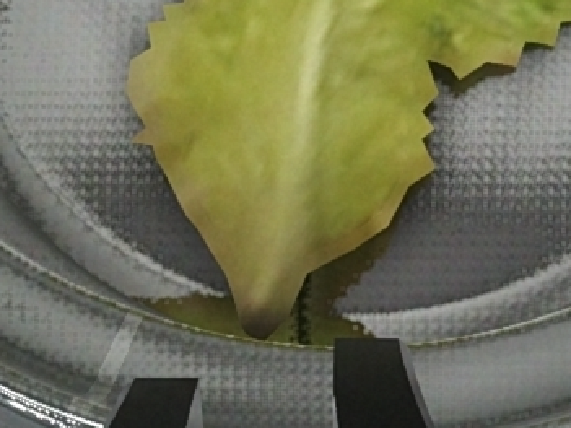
Of point (25, 272) and point (278, 214), which lies nearer to the camera?
A: point (25, 272) B: point (278, 214)
A
Looking at this photo, is point (87, 394) or point (228, 44) farther from where the picture was taken?
A: point (228, 44) B: point (87, 394)
A
Find the distance between point (218, 80) and the camera.
A: 47 centimeters B: 88 centimeters C: 25 centimeters D: 164 centimeters
C
Tell me the distance from the viewpoint to point (111, 233).
A: 17 centimeters B: 26 centimeters C: 41 centimeters
B
I'd like to know the distance between point (87, 394) and point (111, 233).
A: 9 centimeters B: 4 centimeters
A
need distance point (423, 122) to point (278, 214)
A: 9 centimeters B: 5 centimeters C: 7 centimeters D: 14 centimeters
B
How far into the scene is point (423, 122), counting from the camera?
A: 26 centimeters B: 52 centimeters
A
For the log: distance between point (25, 272) and point (228, 44)?
A: 8 centimeters B: 73 centimeters C: 17 centimeters D: 35 centimeters
A
